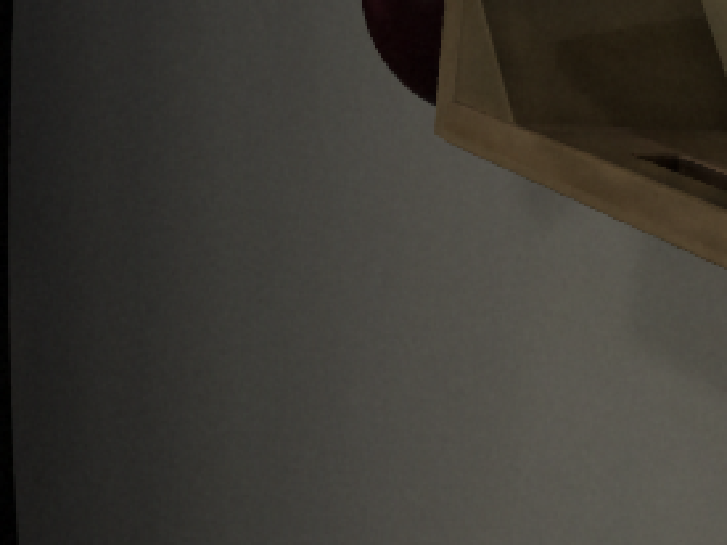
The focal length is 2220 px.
Of point (561, 41) and point (43, 257), the more remote from the camera is point (43, 257).
Along the camera's viewing axis, point (196, 514) is 80.4 centimeters out.
The camera is separated from point (247, 485) by 74.6 centimeters.
A straight line from point (196, 514) to point (43, 257) would be 28.1 centimeters long.
Point (133, 99) sits 89.2 centimeters from the camera.
Of point (516, 125) and point (590, 488), the lower depth value goes to point (516, 125).
